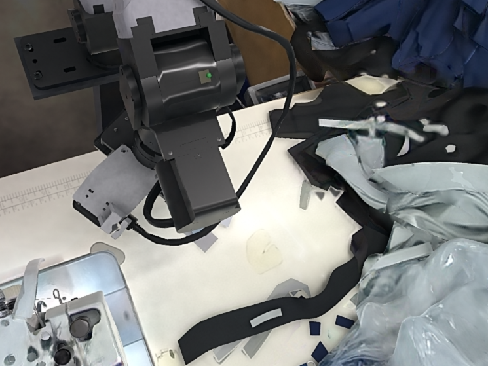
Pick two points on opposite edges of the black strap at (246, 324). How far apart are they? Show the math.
Actual size: about 25.6 cm
Endpoints: (181, 352), (360, 276)
Size in the image = sqrt((360 - 181)^2 + (352 - 276)^2) = 194 px
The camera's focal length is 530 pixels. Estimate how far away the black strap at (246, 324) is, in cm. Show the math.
Distance = focal length * actual size / size in the image = 530 * 25.6 / 194 = 69.9 cm
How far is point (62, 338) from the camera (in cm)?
41.6
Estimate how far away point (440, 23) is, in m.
0.823
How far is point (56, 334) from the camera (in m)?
0.415
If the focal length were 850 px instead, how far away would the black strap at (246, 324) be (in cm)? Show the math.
Distance = focal length * actual size / size in the image = 850 * 25.6 / 194 = 112.2 cm
